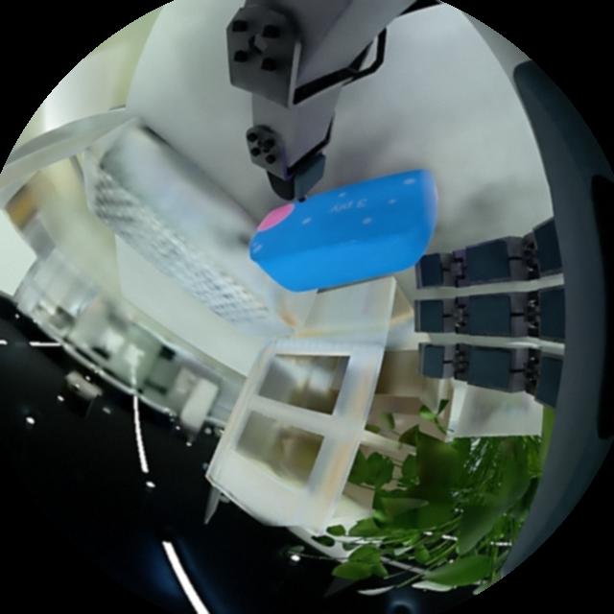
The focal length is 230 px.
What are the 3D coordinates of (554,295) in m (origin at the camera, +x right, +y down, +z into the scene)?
(0.112, -0.005, 0.061)

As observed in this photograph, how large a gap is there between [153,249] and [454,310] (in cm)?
27.4

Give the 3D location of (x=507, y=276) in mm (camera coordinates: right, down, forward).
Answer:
(113, -17, 95)

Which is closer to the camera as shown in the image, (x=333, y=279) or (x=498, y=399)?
(x=333, y=279)

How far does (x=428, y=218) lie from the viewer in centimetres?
9.4

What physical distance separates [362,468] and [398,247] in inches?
13.09

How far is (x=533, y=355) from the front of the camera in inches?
3.22

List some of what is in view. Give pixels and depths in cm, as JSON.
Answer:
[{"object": "blue tissue pack", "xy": [306, 257], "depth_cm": 12.5}, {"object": "potted plant", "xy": [407, 515], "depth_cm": 13.3}, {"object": "white rectangular box", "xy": [177, 221], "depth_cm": 15.8}]

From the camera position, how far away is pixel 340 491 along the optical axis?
4.94 inches

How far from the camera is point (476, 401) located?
21.3 cm

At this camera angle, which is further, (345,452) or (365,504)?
(365,504)

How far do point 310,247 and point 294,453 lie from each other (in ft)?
1.014

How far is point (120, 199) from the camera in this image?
0.139 metres

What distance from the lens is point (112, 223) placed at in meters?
0.178

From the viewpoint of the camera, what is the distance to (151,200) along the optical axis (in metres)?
0.142

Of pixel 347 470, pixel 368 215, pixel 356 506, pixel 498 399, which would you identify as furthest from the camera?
pixel 498 399

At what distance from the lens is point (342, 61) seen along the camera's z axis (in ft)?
0.136

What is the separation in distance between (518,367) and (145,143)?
1.069 ft
